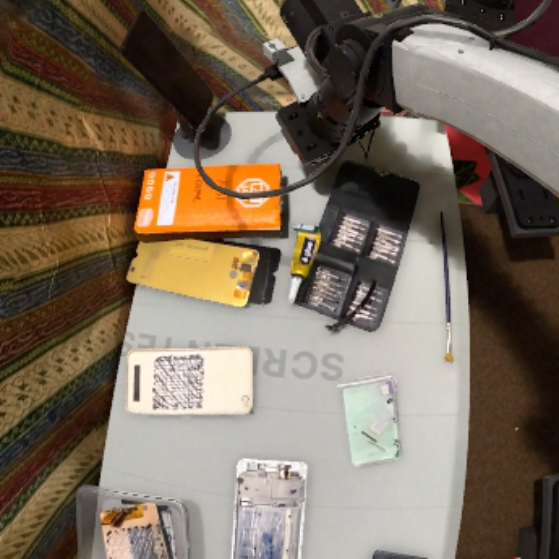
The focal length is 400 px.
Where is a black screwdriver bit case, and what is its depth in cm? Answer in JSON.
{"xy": [360, 227], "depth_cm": 44.3}
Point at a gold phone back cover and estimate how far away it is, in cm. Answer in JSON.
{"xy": [169, 375], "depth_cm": 39.3}
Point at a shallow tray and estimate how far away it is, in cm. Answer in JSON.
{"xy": [370, 402], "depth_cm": 35.9}
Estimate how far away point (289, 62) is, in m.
0.410
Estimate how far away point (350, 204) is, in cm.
46.0
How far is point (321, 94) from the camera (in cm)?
35.0
